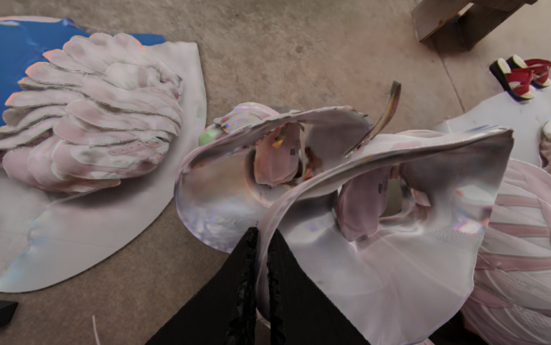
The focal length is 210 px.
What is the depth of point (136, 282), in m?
0.52
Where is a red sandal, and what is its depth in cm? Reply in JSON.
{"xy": [514, 77], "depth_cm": 93.7}
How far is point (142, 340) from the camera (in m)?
0.50
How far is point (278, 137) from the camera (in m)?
0.22
